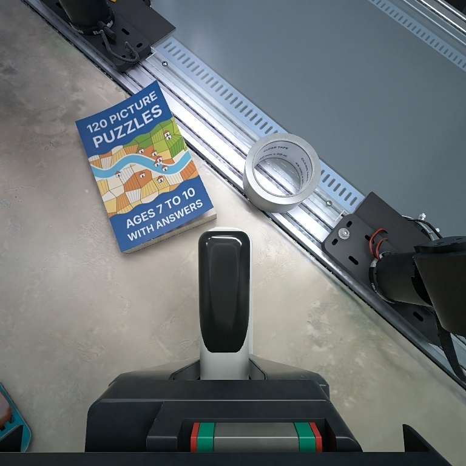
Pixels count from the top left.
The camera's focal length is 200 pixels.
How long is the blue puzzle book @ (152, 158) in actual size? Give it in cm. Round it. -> 20 centimeters.
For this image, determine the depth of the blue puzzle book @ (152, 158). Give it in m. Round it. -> 0.26 meters.
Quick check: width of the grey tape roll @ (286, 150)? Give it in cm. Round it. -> 10 centimeters.
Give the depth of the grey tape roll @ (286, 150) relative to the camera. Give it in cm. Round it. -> 28 centimeters.
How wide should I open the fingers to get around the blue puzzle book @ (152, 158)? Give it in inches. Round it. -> 5 inches.
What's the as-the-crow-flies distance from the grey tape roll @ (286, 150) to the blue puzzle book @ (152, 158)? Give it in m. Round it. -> 0.18 meters.
